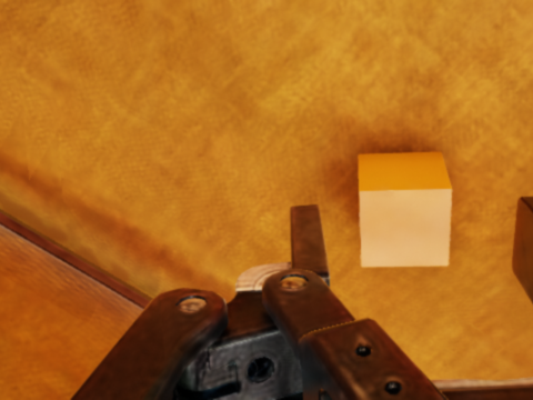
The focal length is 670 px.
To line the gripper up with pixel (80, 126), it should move 9.7 cm left and 1.5 cm up.
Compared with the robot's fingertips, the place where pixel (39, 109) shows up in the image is higher.
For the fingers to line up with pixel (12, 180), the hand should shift 12.4 cm left.
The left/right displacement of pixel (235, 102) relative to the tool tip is 4.7 cm left.
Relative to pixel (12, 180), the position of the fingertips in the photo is lower.
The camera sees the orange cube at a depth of 18.9 cm.
